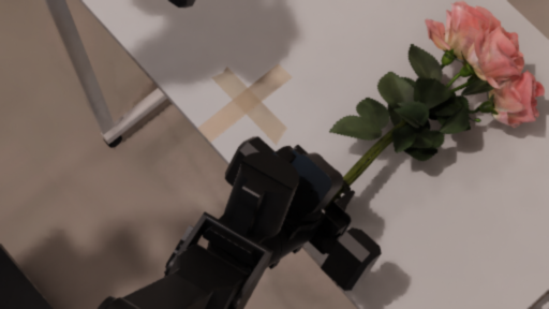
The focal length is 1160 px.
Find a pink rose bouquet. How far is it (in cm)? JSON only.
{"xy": [468, 30], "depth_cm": 131.7}
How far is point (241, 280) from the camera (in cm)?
106.3
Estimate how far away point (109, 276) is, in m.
2.076
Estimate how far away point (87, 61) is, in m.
1.872
